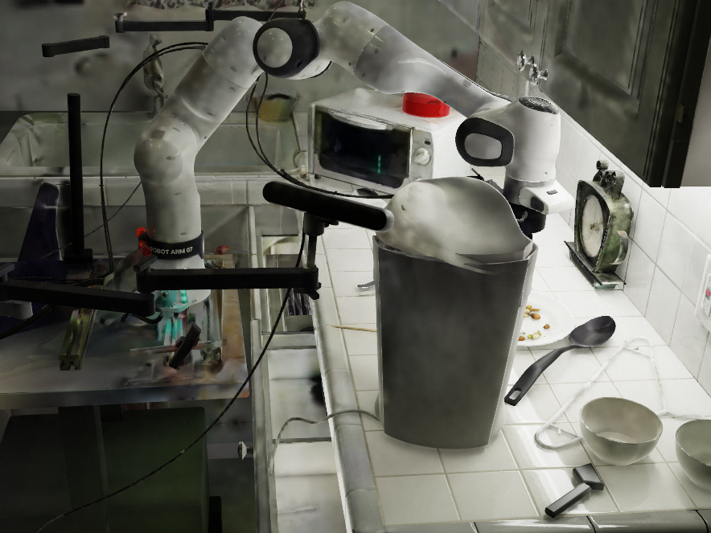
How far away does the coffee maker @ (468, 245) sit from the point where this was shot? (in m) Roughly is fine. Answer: 1.3 meters
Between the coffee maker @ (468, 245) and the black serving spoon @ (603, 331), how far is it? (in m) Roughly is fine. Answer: 0.6 meters
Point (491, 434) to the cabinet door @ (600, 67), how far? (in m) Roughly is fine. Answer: 0.6 meters
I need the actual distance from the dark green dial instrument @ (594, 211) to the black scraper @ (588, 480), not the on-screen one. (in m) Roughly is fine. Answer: 0.7 meters
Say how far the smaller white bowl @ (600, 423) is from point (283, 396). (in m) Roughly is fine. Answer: 0.6 meters
